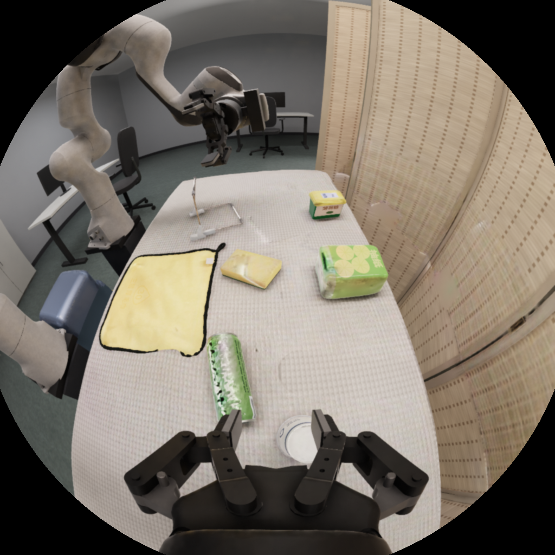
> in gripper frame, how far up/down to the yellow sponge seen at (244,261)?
0.192 m up
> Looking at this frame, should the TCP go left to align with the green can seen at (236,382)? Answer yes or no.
Yes
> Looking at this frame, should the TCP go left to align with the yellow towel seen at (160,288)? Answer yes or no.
Yes
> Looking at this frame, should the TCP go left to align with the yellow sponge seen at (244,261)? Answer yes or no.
Yes
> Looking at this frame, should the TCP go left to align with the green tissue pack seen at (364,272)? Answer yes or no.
No
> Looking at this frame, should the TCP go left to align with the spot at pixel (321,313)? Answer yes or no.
No
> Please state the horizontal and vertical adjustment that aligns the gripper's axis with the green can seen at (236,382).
0.056 m to the left, 0.012 m down
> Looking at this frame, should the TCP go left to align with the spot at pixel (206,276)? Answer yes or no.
Yes
